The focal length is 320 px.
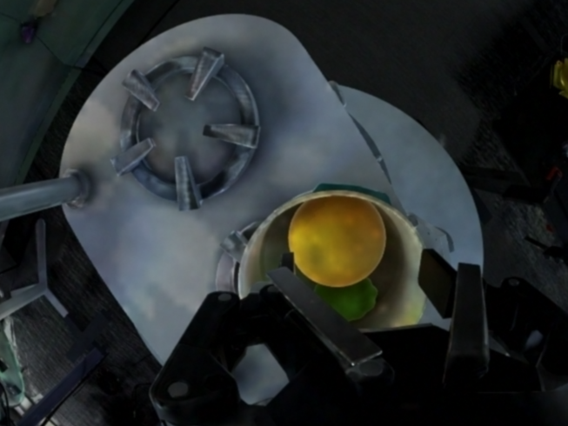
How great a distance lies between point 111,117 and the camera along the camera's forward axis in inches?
10.75

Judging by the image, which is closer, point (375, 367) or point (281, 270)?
point (375, 367)

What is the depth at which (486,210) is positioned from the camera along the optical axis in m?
1.28

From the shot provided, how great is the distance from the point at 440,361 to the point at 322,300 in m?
0.04

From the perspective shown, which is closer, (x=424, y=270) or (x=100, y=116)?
(x=424, y=270)

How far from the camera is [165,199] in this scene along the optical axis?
0.27 meters

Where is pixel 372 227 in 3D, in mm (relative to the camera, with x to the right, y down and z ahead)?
(53, 8, 184)

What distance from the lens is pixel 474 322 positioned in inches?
2.99

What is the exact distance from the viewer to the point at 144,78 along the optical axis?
247 mm

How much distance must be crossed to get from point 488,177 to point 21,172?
209.7cm

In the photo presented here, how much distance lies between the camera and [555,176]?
0.50 metres

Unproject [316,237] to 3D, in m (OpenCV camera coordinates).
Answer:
(0.019, 0.014, 0.183)

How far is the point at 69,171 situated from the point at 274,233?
0.23m

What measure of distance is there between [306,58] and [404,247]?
6.83 inches

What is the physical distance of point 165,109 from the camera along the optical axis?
267 mm

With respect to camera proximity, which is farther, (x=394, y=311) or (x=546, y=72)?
(x=546, y=72)

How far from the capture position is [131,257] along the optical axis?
0.30 m
